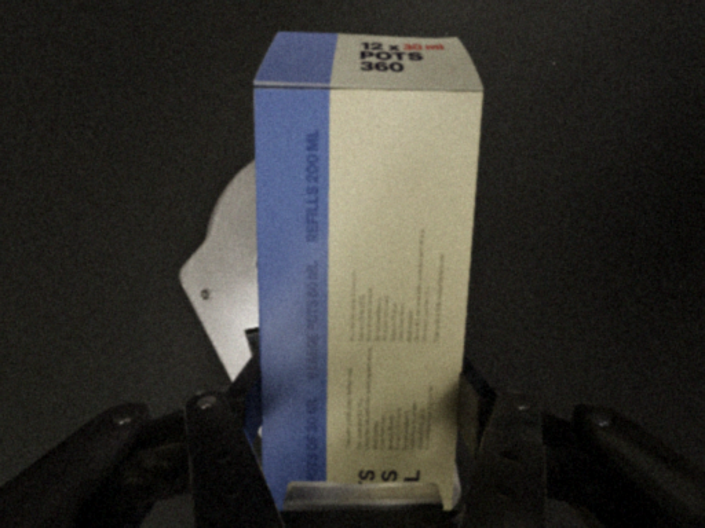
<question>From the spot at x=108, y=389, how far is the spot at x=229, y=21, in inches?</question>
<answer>11.3 in</answer>
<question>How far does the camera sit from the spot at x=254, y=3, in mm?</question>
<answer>202 mm</answer>
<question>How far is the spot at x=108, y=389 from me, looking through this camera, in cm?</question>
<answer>24.4 cm</answer>
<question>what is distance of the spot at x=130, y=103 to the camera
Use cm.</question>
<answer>21.2 cm</answer>
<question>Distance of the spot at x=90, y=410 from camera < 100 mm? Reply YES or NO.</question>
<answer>NO</answer>
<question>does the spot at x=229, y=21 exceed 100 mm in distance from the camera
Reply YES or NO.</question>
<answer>YES</answer>
